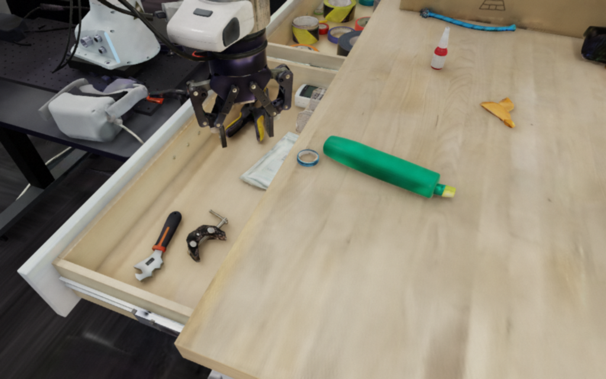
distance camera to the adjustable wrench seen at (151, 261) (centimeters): 70.2
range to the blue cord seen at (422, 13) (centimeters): 106.0
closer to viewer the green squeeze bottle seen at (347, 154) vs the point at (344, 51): green squeeze bottle seen at (347, 154)
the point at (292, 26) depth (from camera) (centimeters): 126.5
